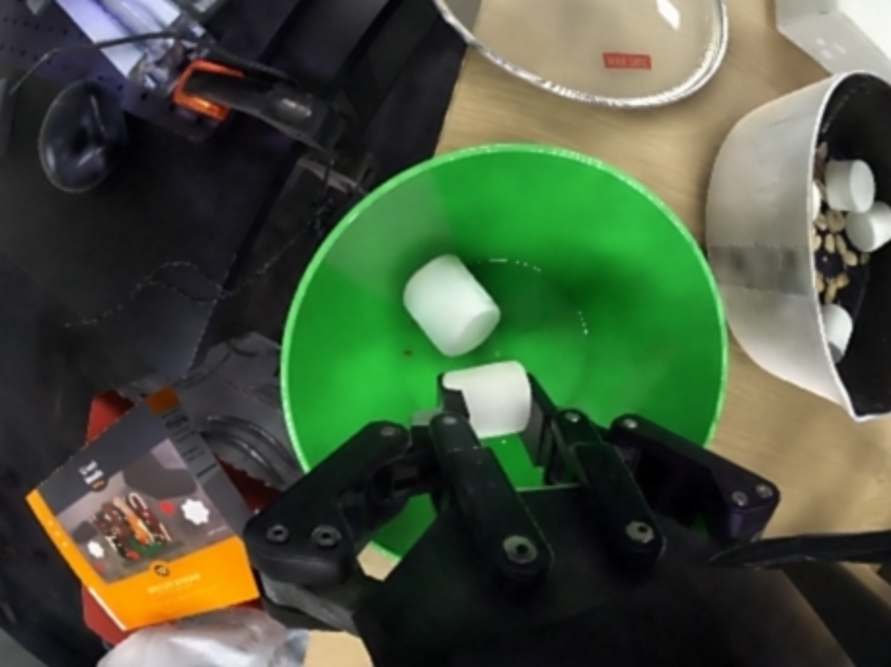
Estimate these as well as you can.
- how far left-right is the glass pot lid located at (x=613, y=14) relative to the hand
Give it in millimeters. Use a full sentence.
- The off-center distance of the glass pot lid located at (x=613, y=14) from the gripper centerline is 63mm to the right.
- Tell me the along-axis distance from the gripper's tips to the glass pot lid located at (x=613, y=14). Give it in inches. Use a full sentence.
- Only counting the approach direction, the glass pot lid located at (x=613, y=14) is forward of the fingertip plane by 1.0in.
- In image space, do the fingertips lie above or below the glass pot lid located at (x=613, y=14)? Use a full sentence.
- In the photo, the fingertips are below the glass pot lid located at (x=613, y=14).
